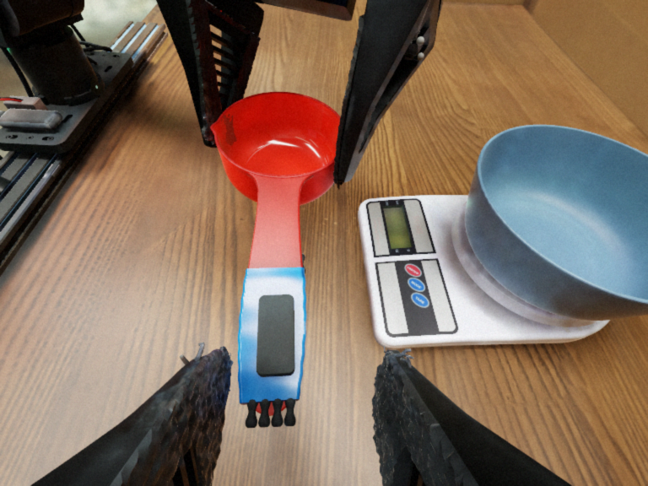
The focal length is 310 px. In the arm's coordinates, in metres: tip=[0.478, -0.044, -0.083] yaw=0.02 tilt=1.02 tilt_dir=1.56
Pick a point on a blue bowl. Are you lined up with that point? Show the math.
Blue bowl: pixel (579, 220)
Going straight down, the gripper lands at: (302, 374)
Gap right in the picture: about 0.254 m
Gap up in the picture: about 0.155 m
Picture right, in the arm's axes = (cos(yaw), sin(yaw)) = (cos(0.02), sin(0.02)) = (1.000, 0.020)
Picture up, in the arm's axes = (-sin(yaw), cos(yaw)) = (-0.020, 1.000)
Move = gap right * picture right + gap up * picture up = 0.254 * (1.000, 0.020) + 0.155 * (-0.020, 1.000) = (0.251, 0.160) m
New position = tip + move = (0.478, -0.044) + (0.251, 0.160) = (0.729, 0.116) m
Length of the move = sqrt(0.251^2 + 0.160^2) = 0.298 m
Lined up (within 0.02 m)? 0.298 >= 0.02, so no
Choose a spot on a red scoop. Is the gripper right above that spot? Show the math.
Red scoop: pixel (294, 159)
Going straight down, the gripper lands at: (302, 374)
Gap right in the picture: about -0.007 m
Gap up in the picture: about 0.123 m
Picture right, in the arm's axes = (cos(yaw), sin(yaw)) = (cos(0.02), sin(0.02)) = (1.000, 0.020)
Picture up, in the arm's axes = (-sin(yaw), cos(yaw)) = (-0.020, 1.000)
Move = gap right * picture right + gap up * picture up = -0.007 * (1.000, 0.020) + 0.123 * (-0.020, 1.000) = (-0.009, 0.123) m
New position = tip + move = (0.478, -0.044) + (-0.009, 0.123) = (0.469, 0.079) m
Length of the move = sqrt((-0.009)^2 + 0.123^2) = 0.123 m
Lined up (within 0.02 m)? 0.123 >= 0.02, so no
